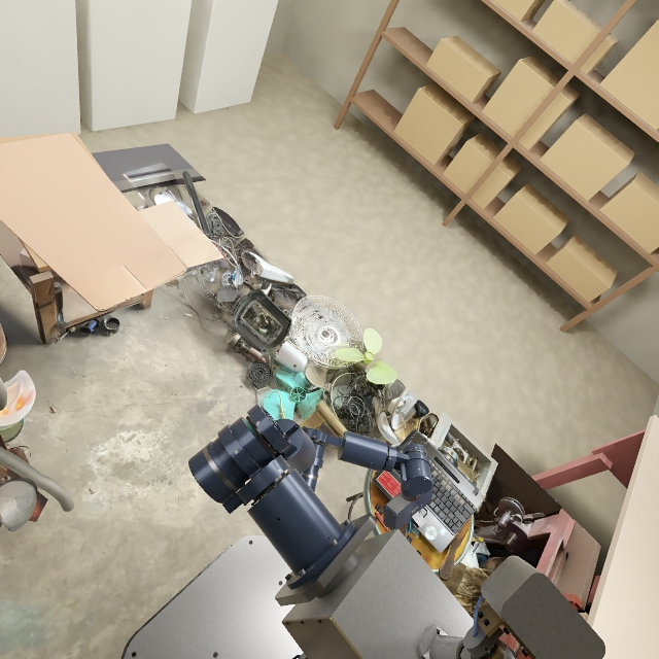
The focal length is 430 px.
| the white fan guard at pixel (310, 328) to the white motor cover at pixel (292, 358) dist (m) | 0.29 |
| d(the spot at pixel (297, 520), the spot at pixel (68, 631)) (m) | 1.15 |
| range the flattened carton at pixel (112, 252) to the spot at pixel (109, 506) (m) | 0.90 |
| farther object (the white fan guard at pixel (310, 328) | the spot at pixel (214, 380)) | white fan guard at pixel (310, 328) |
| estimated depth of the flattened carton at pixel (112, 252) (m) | 1.55 |
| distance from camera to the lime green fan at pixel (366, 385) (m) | 2.16 |
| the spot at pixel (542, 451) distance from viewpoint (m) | 2.52 |
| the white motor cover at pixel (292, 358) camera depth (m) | 2.04 |
